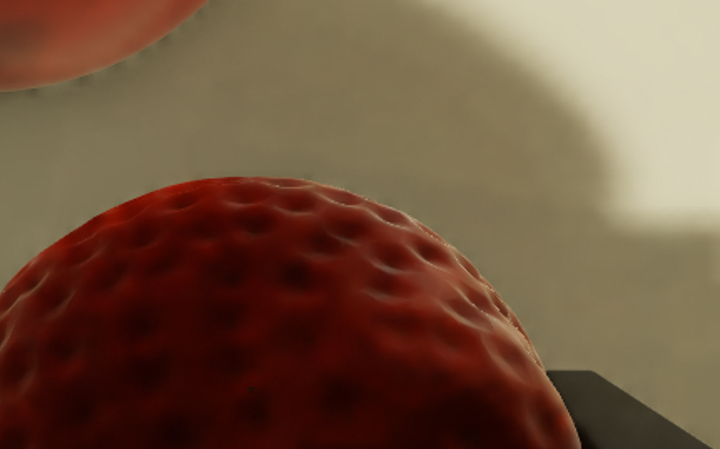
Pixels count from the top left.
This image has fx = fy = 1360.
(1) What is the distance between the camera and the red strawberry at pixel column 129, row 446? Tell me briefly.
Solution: Approximately 75 mm.
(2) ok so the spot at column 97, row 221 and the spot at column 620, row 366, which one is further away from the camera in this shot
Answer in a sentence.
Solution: The spot at column 620, row 366, it's more distant.
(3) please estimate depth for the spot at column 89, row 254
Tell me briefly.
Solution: Roughly 87 mm.
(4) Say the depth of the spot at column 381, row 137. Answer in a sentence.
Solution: It's 188 mm away.
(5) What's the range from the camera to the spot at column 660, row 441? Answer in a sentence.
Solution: I'd say 88 mm.
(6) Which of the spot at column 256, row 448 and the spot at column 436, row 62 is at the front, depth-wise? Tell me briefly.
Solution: Looks like the spot at column 256, row 448.
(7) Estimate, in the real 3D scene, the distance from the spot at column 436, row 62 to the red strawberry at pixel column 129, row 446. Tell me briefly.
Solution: Just about 123 mm.
